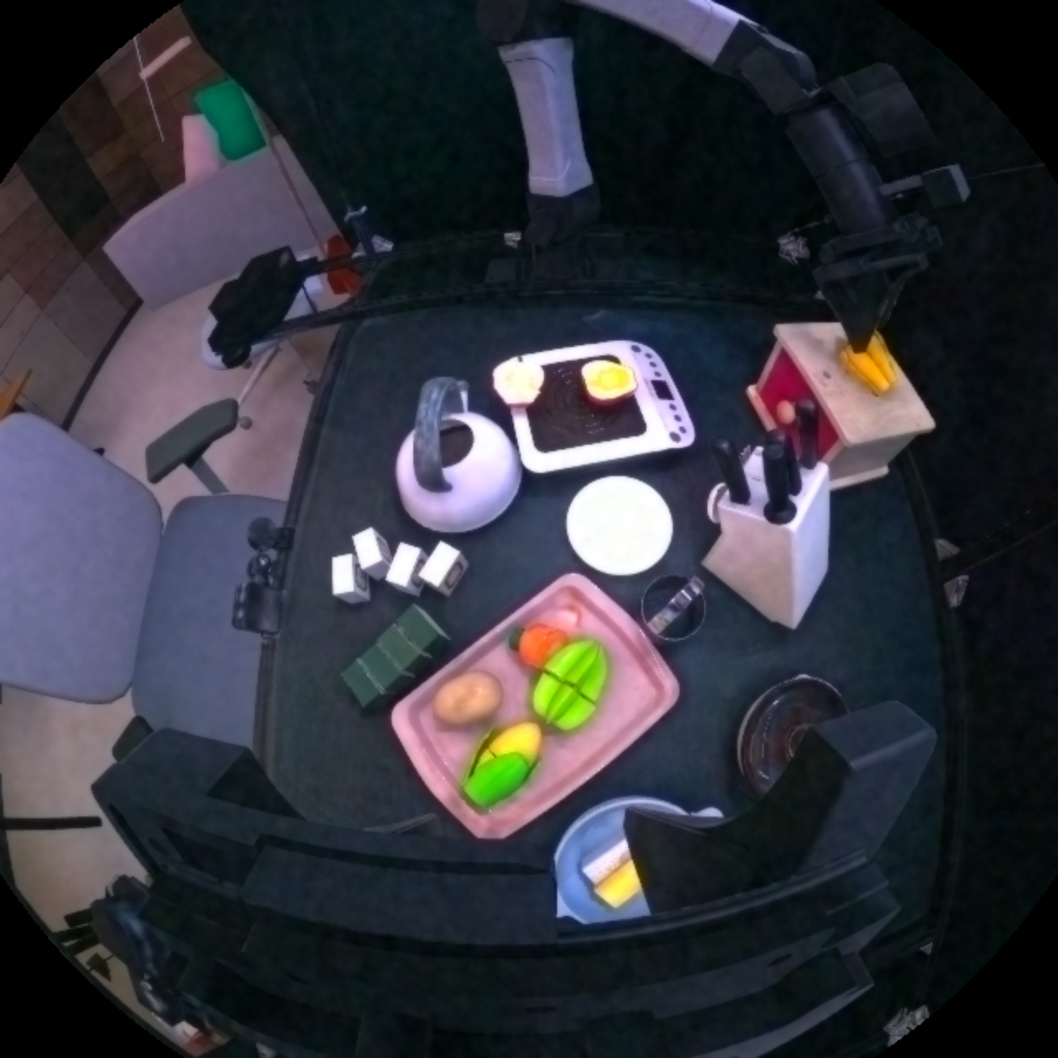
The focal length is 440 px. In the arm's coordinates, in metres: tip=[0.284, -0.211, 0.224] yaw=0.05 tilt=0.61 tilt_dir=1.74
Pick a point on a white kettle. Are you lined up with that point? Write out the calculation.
White kettle: at (447, 463)
Where the gripper would land if lowered straight down: (551, 753)
Error right in the picture ≈ -0.093 m
Error up in the picture ≈ 0.284 m
Picture right, in the arm's axes = (cos(yaw), sin(yaw)) = (cos(0.05), sin(0.05)) = (0.999, 0.050)
Picture up, in the arm's axes = (-sin(yaw), cos(yaw)) = (-0.050, 0.999)
Move = error right · picture right + error up · picture up = -0.093 · (0.999, 0.050) + 0.284 · (-0.050, 0.999) = (-0.107, 0.279) m
Target = tip + move = (0.284, -0.211) + (-0.107, 0.279) = (0.177, 0.068) m
Length of the move = √((-0.107)² + 0.279²) = 0.299 m
Lined up (within 0.02 m)? 0.299 ≥ 0.02, so no
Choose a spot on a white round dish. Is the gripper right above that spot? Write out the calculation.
White round dish: at (624, 544)
Where the gripper would land if lowered straight down: (551, 753)
Error right in the picture ≈ 0.077 m
Error up in the picture ≈ 0.181 m
Picture right, in the arm's axes = (cos(yaw), sin(yaw)) = (cos(0.05), sin(0.05)) = (0.999, 0.050)
Picture up, in the arm's axes = (-sin(yaw), cos(yaw)) = (-0.050, 0.999)
Move = error right · picture right + error up · picture up = 0.077 · (0.999, 0.050) + 0.181 · (-0.050, 0.999) = (0.068, 0.185) m
Target = tip + move = (0.284, -0.211) + (0.068, 0.185) = (0.352, -0.026) m
Length of the move = √(0.068² + 0.185²) = 0.197 m
Lined up (within 0.02 m)? 0.197 ≥ 0.02, so no
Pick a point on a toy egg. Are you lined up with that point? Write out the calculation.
Toy egg: at (462, 693)
Where the gripper would land if lowered straight down: (551, 753)
Error right in the picture ≈ -0.065 m
Error up in the picture ≈ 0.053 m
Picture right, in the arm's axes = (cos(yaw), sin(yaw)) = (cos(0.05), sin(0.05)) = (0.999, 0.050)
Picture up, in the arm's axes = (-sin(yaw), cos(yaw)) = (-0.050, 0.999)
Move = error right · picture right + error up · picture up = -0.065 · (0.999, 0.050) + 0.053 · (-0.050, 0.999) = (-0.068, 0.050) m
Target = tip + move = (0.284, -0.211) + (-0.068, 0.050) = (0.216, -0.161) m
Length of the move = √((-0.068)² + 0.050²) = 0.084 m
Lined up (within 0.02 m)? 0.084 ≥ 0.02, so no
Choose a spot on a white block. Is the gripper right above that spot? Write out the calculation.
White block: at (440, 564)
Where the gripper would land if lowered straight down: (551, 753)
Error right in the picture ≈ -0.085 m
Error up in the picture ≈ 0.162 m
Picture right, in the arm's axes = (cos(yaw), sin(yaw)) = (cos(0.05), sin(0.05)) = (0.999, 0.050)
Picture up, in the arm's axes = (-sin(yaw), cos(yaw)) = (-0.050, 0.999)
Move = error right · picture right + error up · picture up = -0.085 · (0.999, 0.050) + 0.162 · (-0.050, 0.999) = (-0.093, 0.158) m
Target = tip + move = (0.284, -0.211) + (-0.093, 0.158) = (0.191, -0.053) m
Length of the move = √((-0.093)² + 0.158²) = 0.183 m
Lined up (within 0.02 m)? 0.183 ≥ 0.02, so no
